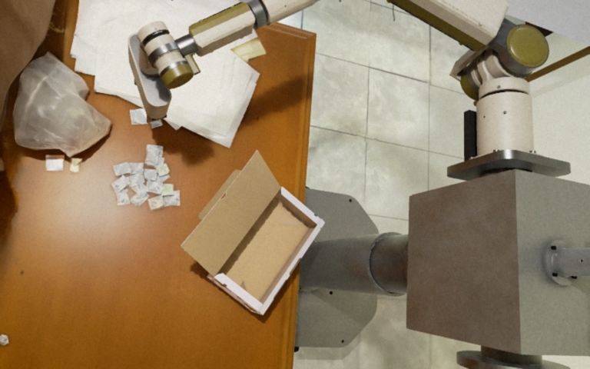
[request] Which is further into the scene, the translucent plastic bag at (x=39, y=102) or the open cardboard box at (x=263, y=224)?
[reply] the open cardboard box
[request] Give me the direct distance from the translucent plastic bag at (x=39, y=102) to the open cardboard box at (x=263, y=224). In cm, please. Roughly is fine.
[reply] 59 cm
[request] Farther one, point (x=316, y=250) or point (x=104, y=30)?
[reply] point (x=316, y=250)
[request] What is the distance between the camera and point (x=478, y=86), in cm? Roughly is fine.
[reply] 83 cm
[request] depth from camera for point (x=273, y=293)
In cm, please. Roughly is fine.
[reply] 101 cm
[request] From where this photo was taken, how far away is point (x=297, y=319), in cm? Roughly is fine.
[reply] 153 cm
